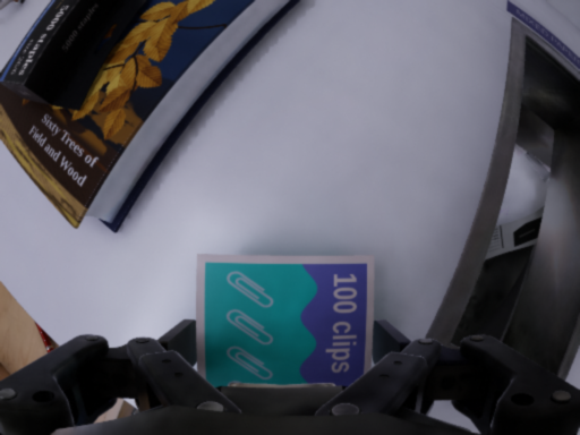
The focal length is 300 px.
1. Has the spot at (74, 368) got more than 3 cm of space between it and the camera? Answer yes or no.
Yes
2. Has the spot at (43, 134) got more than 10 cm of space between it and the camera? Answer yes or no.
Yes
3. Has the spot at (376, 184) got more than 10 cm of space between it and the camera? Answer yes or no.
Yes
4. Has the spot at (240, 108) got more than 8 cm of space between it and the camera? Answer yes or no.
Yes
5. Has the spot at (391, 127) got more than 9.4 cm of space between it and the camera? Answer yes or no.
Yes
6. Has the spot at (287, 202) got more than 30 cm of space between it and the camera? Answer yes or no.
No
